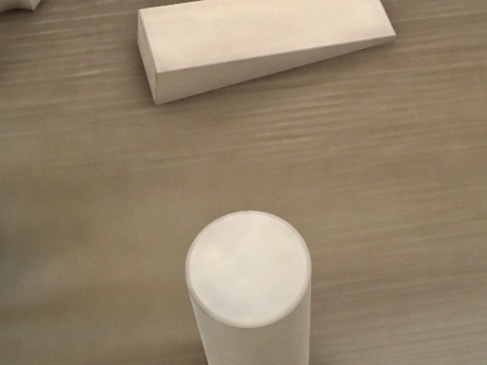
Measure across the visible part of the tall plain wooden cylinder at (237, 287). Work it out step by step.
Real size ≈ 2.8 cm
Opposite edges: (187, 287), (311, 287)
Size in the image = 311 - 187 = 124 px
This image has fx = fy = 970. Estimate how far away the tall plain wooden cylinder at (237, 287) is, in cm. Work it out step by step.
Depth = focal length * real size / size in the image = 970 * 2.8 / 124 = 21.9 cm
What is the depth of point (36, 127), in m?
0.35
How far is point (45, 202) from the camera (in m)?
0.33
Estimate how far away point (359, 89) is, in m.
0.35
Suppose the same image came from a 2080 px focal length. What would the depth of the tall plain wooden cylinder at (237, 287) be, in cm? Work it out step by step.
Depth = focal length * real size / size in the image = 2080 * 2.8 / 124 = 47.0 cm
